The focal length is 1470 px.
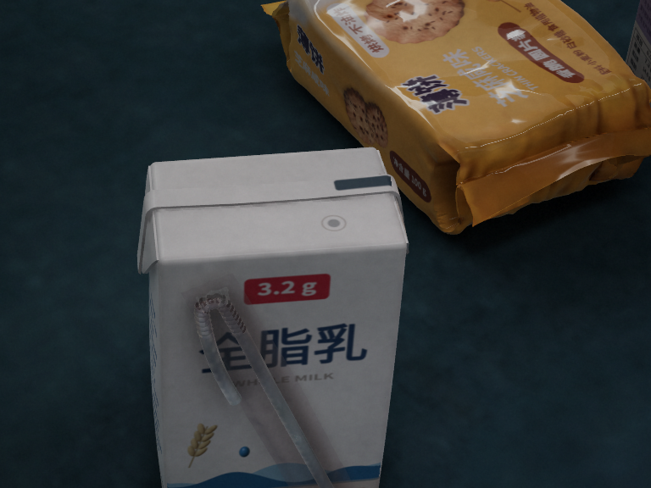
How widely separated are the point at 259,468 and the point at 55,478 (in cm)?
6.7

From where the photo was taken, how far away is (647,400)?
0.481m

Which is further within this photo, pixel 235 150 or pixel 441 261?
pixel 235 150

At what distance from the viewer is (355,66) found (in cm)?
54.4

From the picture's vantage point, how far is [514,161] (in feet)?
1.688

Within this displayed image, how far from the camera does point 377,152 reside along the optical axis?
400 mm

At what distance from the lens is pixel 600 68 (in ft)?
1.761

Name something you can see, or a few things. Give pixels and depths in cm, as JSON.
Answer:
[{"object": "white drink carton", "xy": [281, 241], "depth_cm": 37.0}]

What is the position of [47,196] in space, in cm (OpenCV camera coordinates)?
(-10.3, -1.7, 54.3)

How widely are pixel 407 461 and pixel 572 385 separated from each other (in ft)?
0.217

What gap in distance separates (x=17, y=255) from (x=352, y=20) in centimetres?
15.4

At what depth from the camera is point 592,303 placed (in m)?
0.515

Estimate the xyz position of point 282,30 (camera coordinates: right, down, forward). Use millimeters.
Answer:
(-18, -88, 602)

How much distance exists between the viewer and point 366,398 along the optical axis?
40.7cm

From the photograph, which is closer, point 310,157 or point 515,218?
point 310,157

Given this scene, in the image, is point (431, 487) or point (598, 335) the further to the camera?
point (598, 335)

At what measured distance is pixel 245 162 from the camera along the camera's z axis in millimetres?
393

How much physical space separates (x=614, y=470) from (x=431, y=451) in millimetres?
57
